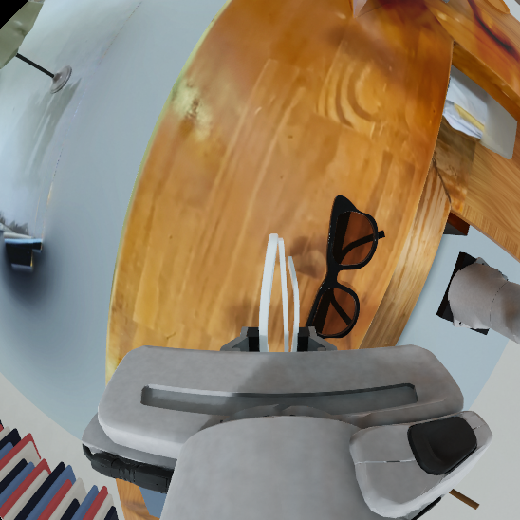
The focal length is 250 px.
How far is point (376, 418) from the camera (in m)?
0.084
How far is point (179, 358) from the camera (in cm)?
13.9
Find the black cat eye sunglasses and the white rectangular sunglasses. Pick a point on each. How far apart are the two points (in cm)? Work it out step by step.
Black cat eye sunglasses: pixel (330, 317), depth: about 26.9 cm
White rectangular sunglasses: pixel (264, 343), depth: about 18.6 cm
Gap across the image: about 6.9 cm
Depth gap = 26.9 - 18.6 = 8.3 cm
Distance = sqrt(gap across the image^2 + depth gap^2) = sqrt(6.9^2 + 8.3^2) = 10.8 cm
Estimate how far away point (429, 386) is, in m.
0.107
